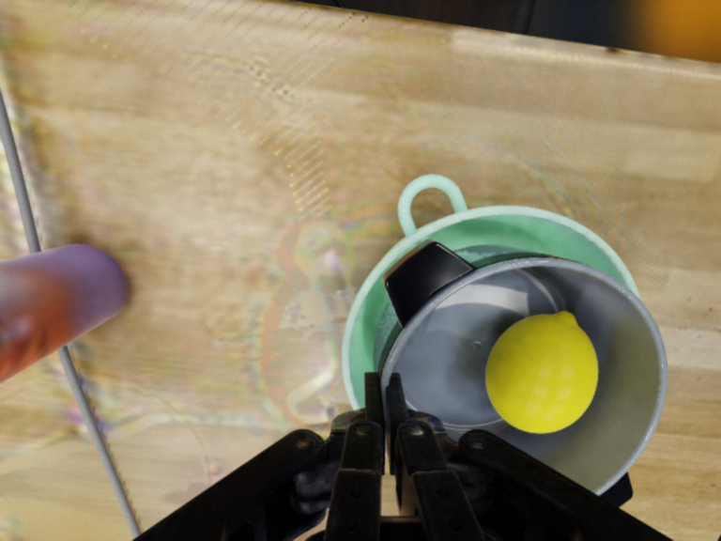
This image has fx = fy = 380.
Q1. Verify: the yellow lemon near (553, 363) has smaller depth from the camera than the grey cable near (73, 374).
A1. yes

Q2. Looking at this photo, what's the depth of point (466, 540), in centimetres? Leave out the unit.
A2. 8.0

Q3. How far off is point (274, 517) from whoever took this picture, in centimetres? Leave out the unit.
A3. 11.3

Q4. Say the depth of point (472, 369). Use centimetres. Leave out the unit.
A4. 21.7

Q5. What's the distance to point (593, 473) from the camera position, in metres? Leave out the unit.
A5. 0.177

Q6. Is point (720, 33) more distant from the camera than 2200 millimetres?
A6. no

